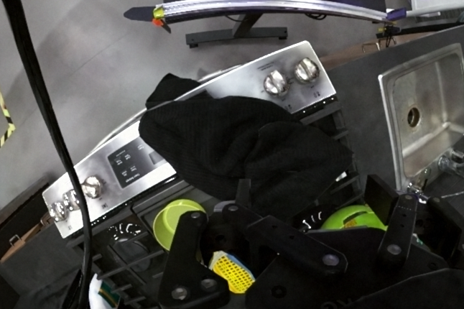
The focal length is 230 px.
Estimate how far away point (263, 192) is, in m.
0.400
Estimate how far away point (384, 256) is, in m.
0.068
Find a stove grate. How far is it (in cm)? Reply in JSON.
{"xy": [339, 131], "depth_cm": 46.9}
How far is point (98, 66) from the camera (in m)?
1.061
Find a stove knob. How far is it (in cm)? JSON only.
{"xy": [96, 185], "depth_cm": 41.1}
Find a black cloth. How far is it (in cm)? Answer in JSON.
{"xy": [238, 139], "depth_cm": 40.2}
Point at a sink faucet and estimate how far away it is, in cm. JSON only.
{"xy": [452, 169], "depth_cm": 64.7}
